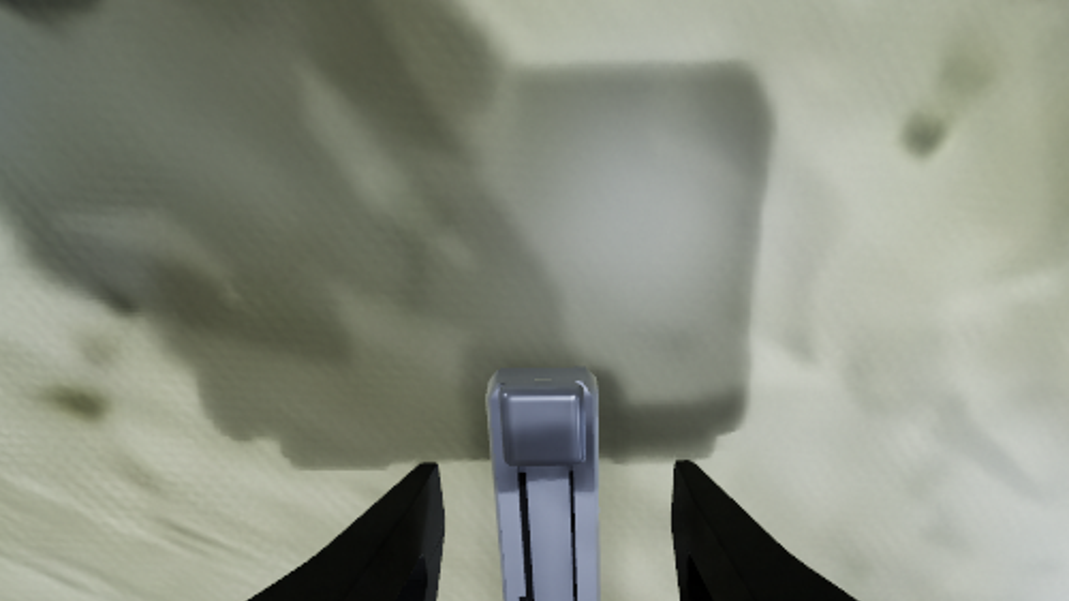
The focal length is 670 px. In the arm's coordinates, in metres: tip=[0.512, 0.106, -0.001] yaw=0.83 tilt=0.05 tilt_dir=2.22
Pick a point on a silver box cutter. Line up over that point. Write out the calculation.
Silver box cutter: pixel (527, 439)
Spot straight below the gripper: (557, 442)
Offset right in the image ~ -0.006 m
Offset up in the image ~ 0.000 m
Image right, in the arm's axes = (cos(yaw), sin(yaw)) = (cos(0.83), sin(0.83)) = (0.675, 0.738)
Image up, in the arm's axes = (-sin(yaw), cos(yaw)) = (-0.738, 0.675)
Move = offset right * image right + offset up * image up = -0.006 * (0.675, 0.738) + 0.000 * (-0.738, 0.675) = (-0.004, -0.004) m
Goal = tip + move = (0.512, 0.106) + (-0.004, -0.004) = (0.508, 0.102) m
Distance to move = sqrt((-0.004)**2 + (-0.004)**2) = 0.006 m
Lined up before the move (within 0.02 m)? 0.006 < 0.02, so yes
